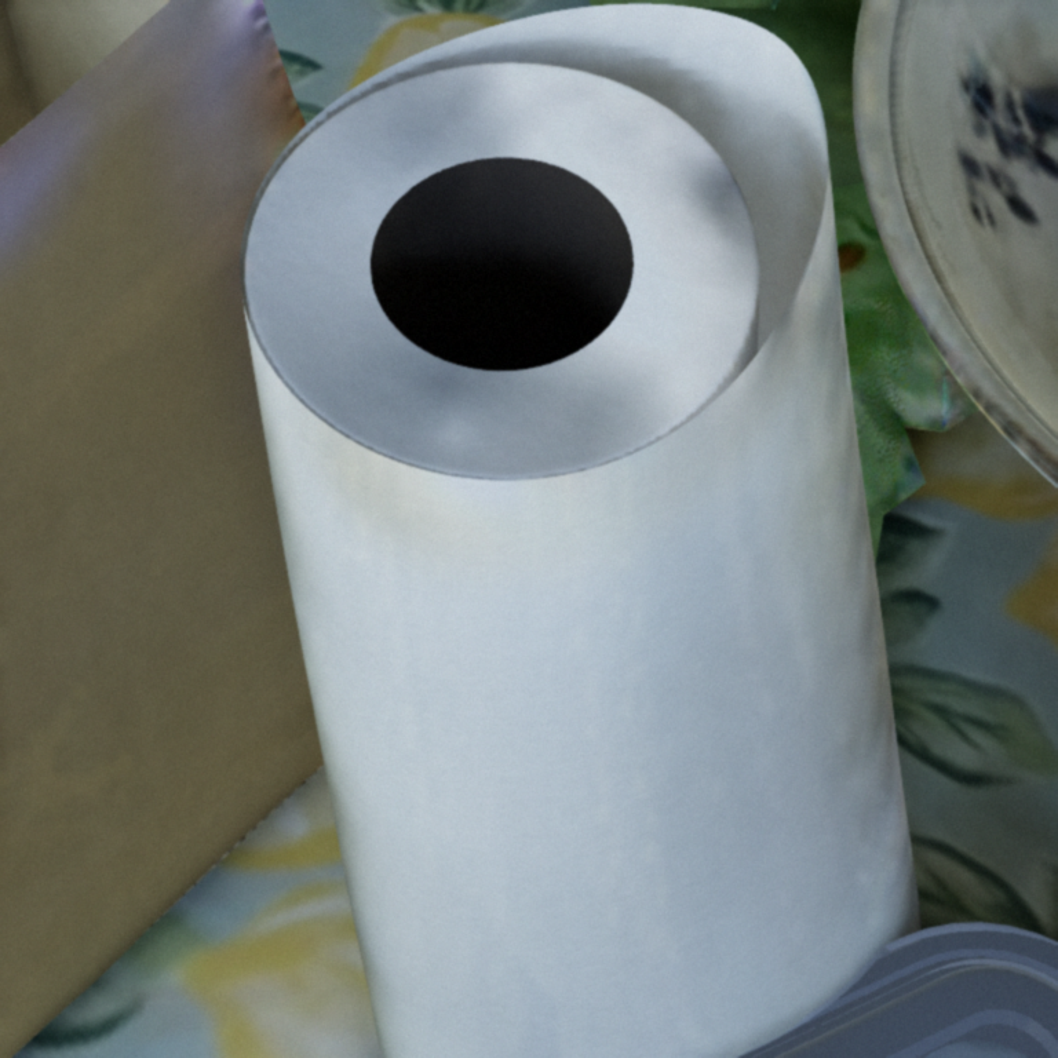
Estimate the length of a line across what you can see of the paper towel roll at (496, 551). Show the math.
True span ≈ 11.1 cm
Opposite edges: (288, 577), (866, 507)
Span in pixels = √((866 − 288)² + (577 − 507)²) = 582 px
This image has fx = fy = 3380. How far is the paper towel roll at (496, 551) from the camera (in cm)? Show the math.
Depth = focal length × true span / span in pixels = 3380 × 11.1 / 582 = 64.5 cm
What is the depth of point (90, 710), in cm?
69.7
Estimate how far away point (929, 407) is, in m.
0.854
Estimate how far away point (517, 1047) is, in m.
0.708
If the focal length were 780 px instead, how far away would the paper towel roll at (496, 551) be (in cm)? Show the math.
Depth = focal length × true span / span in pixels = 780 × 11.1 / 582 = 14.9 cm
